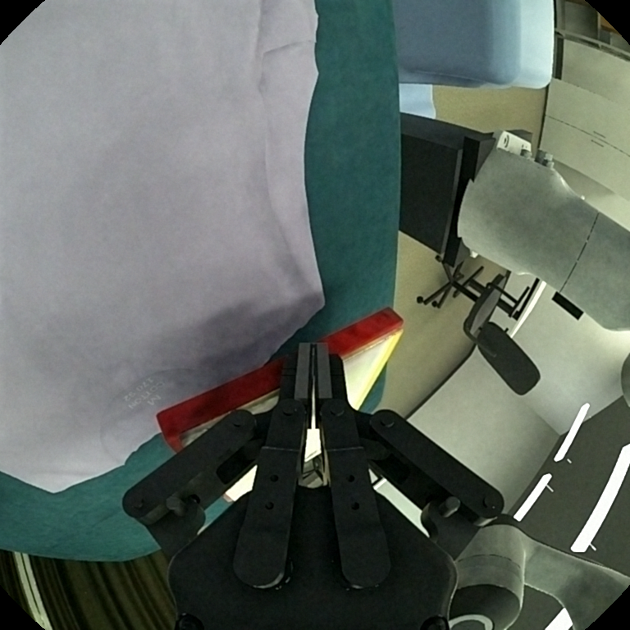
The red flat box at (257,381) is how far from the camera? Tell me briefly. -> Roughly 0.139 m from the viewpoint.
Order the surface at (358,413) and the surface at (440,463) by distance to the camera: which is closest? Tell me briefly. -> The surface at (440,463), by the look of it.
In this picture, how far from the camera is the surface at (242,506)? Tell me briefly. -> 0.070 m or so.
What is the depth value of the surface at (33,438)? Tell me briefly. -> That's 0.124 m.
